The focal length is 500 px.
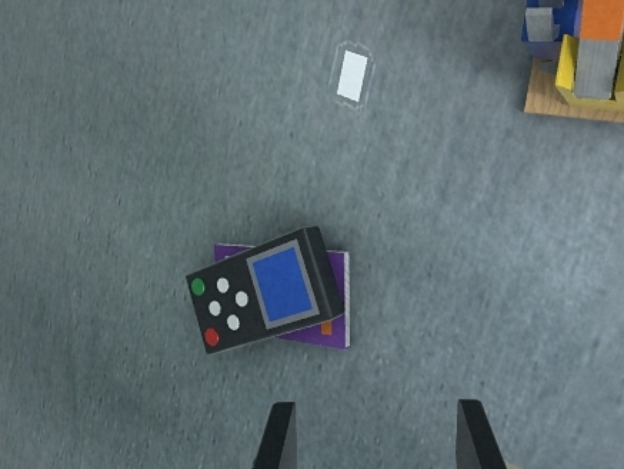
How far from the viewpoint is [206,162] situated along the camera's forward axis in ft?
1.27

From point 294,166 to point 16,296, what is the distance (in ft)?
1.23

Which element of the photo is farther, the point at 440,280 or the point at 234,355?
the point at 234,355

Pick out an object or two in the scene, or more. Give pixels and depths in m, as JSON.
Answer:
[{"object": "controller", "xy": [273, 273], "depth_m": 0.327}]

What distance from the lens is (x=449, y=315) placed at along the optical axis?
29.0 cm

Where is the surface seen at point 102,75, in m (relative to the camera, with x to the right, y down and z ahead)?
(-0.183, -0.141, 0.449)

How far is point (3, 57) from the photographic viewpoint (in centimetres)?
53.5

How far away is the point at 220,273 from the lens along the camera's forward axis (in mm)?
352

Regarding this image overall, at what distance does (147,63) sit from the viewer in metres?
0.42

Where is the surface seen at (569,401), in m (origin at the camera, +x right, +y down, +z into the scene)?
(0.136, 0.088, 0.257)

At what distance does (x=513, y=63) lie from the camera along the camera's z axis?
10.00 inches

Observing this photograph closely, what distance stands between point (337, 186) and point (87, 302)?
0.944ft

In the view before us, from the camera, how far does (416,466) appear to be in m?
0.31

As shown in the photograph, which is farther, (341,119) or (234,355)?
(234,355)

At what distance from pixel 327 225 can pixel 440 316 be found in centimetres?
9.4

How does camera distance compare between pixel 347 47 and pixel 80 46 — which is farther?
pixel 80 46

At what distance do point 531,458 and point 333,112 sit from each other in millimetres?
234

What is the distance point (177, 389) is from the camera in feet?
1.40
